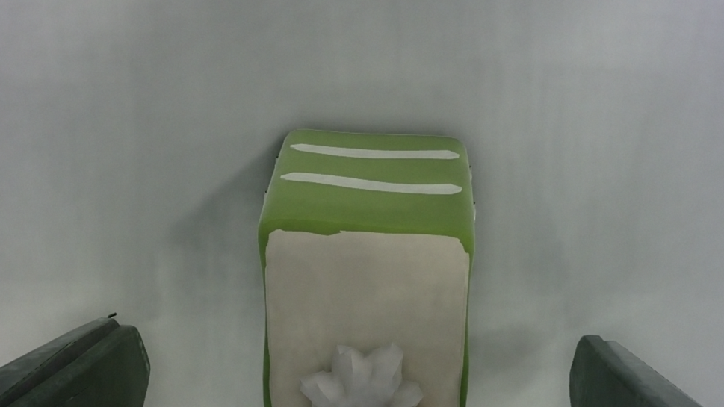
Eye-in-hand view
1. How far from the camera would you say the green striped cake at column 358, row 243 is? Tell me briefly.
Approximately 11.3 cm.
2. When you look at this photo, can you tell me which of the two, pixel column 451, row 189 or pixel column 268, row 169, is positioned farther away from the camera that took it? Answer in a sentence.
Pixel column 268, row 169 is more distant.
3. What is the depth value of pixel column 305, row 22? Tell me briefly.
Roughly 13.7 cm from the viewpoint.
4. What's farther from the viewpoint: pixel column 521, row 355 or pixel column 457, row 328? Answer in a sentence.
Pixel column 521, row 355 is the farther one.
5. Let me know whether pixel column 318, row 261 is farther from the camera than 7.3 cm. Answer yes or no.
Yes.
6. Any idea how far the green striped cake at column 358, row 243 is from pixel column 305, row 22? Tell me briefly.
Somewhere around 4.1 cm.
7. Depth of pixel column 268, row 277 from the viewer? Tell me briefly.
Depth: 11.6 cm.
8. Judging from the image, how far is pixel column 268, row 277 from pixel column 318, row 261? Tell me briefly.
roughly 0.7 cm
